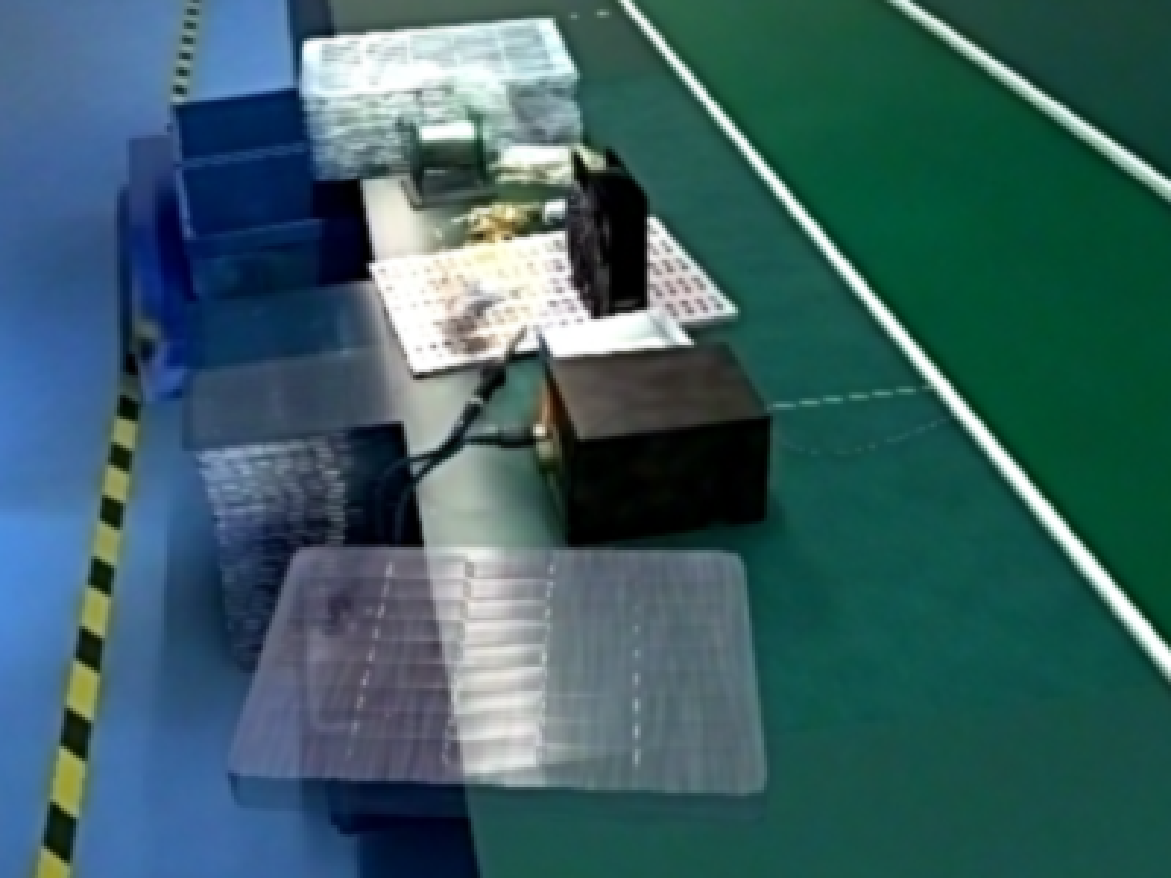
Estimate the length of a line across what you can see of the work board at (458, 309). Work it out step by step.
Real size ≈ 18.9 cm
Edges: (389, 322), (570, 289)
Size in pixels = √((570 − 389)² + (322 − 289)²) = 184 px
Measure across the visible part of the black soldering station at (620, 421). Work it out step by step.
Real size ≈ 15.4 cm
Edges: (611, 351), (636, 538)
Size in pixels = √((636 − 611)² + (538 − 351)²) = 189 px
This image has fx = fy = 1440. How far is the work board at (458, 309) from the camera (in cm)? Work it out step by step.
Distance = focal length × real size ÷ size in pixels = 1440 × 18.9 ÷ 184 = 147.9 cm
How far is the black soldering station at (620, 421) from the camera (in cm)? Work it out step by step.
Distance = focal length × real size ÷ size in pixels = 1440 × 15.4 ÷ 189 = 117.3 cm
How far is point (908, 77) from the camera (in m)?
1.964
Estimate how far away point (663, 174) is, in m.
1.731
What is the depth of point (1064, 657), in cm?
97.2
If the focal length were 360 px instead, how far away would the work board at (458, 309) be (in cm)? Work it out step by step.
Distance = focal length × real size ÷ size in pixels = 360 × 18.9 ÷ 184 = 37.0 cm
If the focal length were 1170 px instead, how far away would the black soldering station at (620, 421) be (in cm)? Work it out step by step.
Distance = focal length × real size ÷ size in pixels = 1170 × 15.4 ÷ 189 = 95.3 cm
